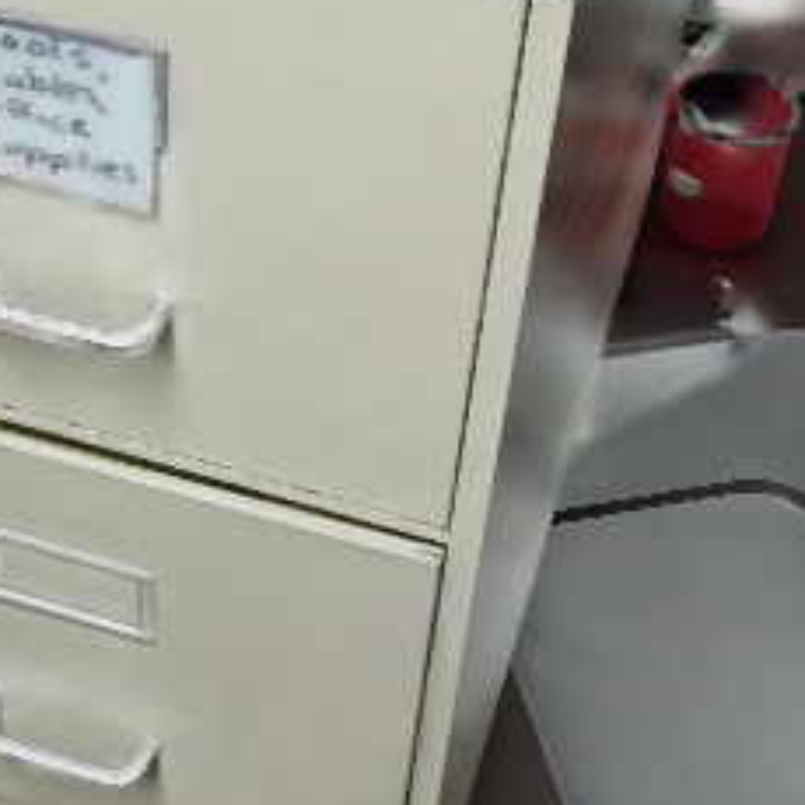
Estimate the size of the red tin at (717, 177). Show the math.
Physical span ≈ 13.5 cm
Opposite edges: (697, 244), (751, 66)
Apparent span = √((751 − 697)² + (244 − 66)²) = 186 px
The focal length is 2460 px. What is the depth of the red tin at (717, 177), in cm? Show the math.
Distance = focal length × physical span / apparent span = 2460 × 13.5 / 186 = 178.5 cm
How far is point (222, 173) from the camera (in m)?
0.959
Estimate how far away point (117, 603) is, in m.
1.164
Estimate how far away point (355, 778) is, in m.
1.196
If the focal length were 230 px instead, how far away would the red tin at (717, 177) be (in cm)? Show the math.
Distance = focal length × physical span / apparent span = 230 × 13.5 / 186 = 16.7 cm
